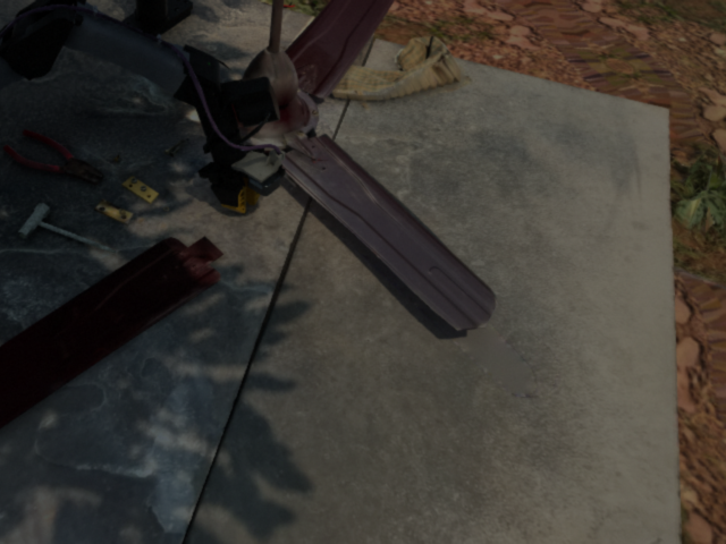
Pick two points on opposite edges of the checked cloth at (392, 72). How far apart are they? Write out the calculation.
Physical span ≈ 26.2 cm
Opposite edges: (334, 88), (452, 56)
Apparent span = √((452 − 334)² + (88 − 56)²) = 122 px
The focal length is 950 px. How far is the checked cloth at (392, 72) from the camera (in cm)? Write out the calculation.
Distance from the camera = focal length × physical span / apparent span = 950 × 26.2 / 122 = 204.0 cm
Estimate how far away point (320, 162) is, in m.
1.705
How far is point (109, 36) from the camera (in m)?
1.391
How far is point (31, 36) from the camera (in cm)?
135.3
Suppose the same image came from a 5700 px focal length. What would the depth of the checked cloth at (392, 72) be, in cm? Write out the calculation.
Distance from the camera = focal length × physical span / apparent span = 5700 × 26.2 / 122 = 1224.1 cm
